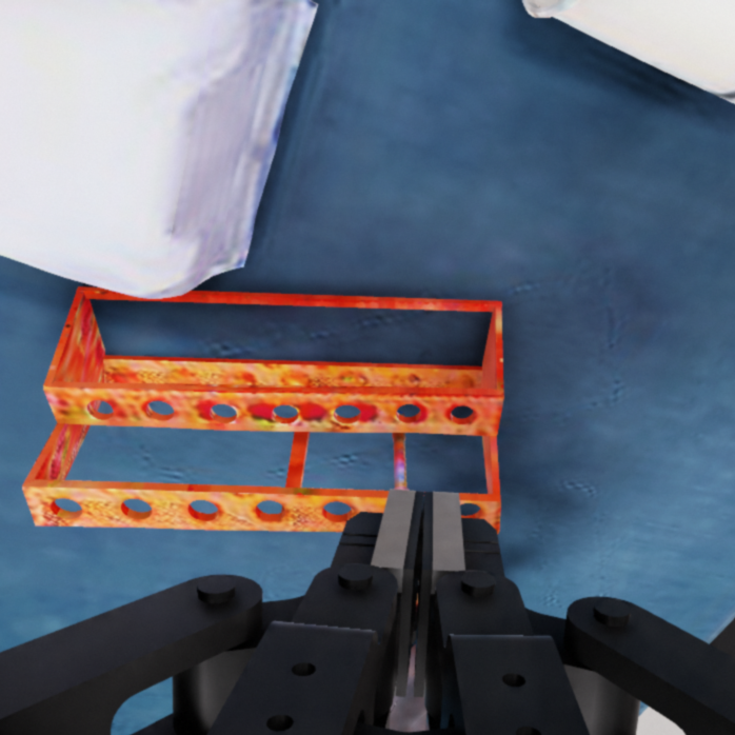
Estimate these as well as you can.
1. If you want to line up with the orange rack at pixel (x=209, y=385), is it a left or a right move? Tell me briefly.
Looks like left.
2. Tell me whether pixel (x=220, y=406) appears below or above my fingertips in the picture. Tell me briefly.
Pixel (x=220, y=406) appears above the fingertips in the picture.
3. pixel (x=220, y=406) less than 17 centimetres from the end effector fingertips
nope
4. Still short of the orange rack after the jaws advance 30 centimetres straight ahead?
nope
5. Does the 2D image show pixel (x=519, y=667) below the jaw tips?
Yep.
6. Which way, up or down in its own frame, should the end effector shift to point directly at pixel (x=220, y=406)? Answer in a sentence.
Move the gripper down.
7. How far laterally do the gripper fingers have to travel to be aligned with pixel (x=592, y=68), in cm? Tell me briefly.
Approximately 5.9 centimetres to the right.
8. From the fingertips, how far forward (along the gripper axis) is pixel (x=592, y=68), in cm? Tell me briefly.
Approx. 18.1 centimetres.
